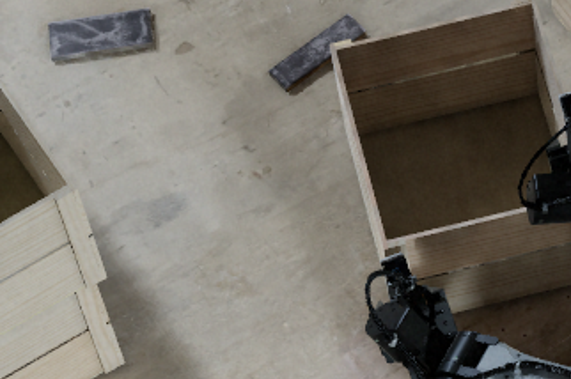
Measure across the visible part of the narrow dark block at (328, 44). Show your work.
True size ~ 15.7 cm
Edge pixels: (276, 82), (359, 23)
Apparent size = sqrt((359 - 276)**2 + (82 - 23)**2) = 102 px
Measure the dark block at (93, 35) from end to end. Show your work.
True size ~ 15.6 cm
Edge pixels: (49, 42), (152, 27)
Apparent size = sqrt((152 - 49)**2 + (42 - 27)**2) = 104 px
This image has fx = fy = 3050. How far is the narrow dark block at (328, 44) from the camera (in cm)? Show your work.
Depth = focal length * true size / apparent size = 3050 * 15.7 / 102 = 469.5 cm
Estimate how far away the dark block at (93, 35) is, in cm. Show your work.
Depth = focal length * true size / apparent size = 3050 * 15.6 / 104 = 457.5 cm
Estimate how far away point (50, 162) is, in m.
3.96
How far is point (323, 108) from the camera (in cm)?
452.0
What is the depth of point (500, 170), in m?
4.44
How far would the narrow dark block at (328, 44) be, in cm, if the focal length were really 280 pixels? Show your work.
Depth = focal length * true size / apparent size = 280 * 15.7 / 102 = 43.1 cm
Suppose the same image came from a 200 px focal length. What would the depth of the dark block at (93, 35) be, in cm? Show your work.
Depth = focal length * true size / apparent size = 200 * 15.6 / 104 = 30.0 cm
